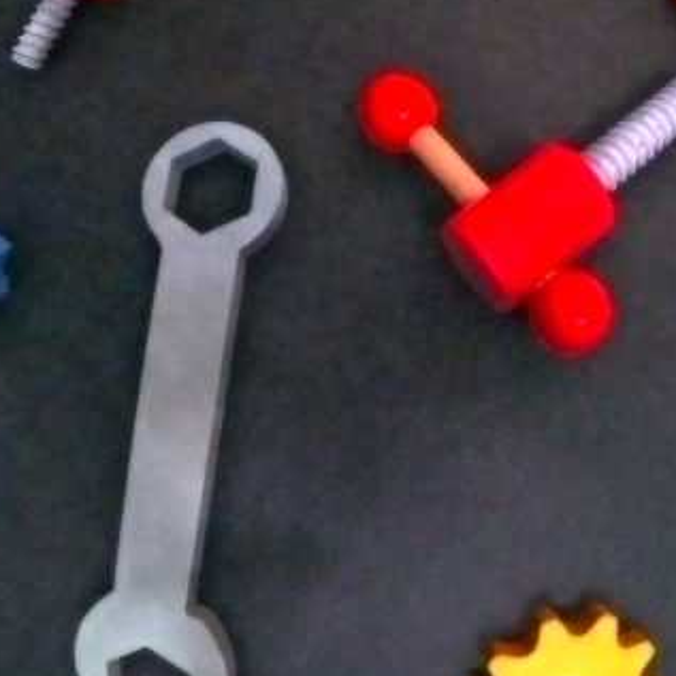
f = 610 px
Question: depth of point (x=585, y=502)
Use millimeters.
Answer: roughly 147 mm

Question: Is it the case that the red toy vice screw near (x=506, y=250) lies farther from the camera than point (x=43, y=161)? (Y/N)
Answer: N

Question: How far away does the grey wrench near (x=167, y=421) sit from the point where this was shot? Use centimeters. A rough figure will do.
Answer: roughly 15 cm

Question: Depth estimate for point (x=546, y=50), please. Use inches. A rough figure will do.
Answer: roughly 6 in

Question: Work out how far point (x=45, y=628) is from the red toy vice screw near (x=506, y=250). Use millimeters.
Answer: roughly 163 mm

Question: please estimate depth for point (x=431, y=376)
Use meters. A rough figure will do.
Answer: roughly 0.15 m

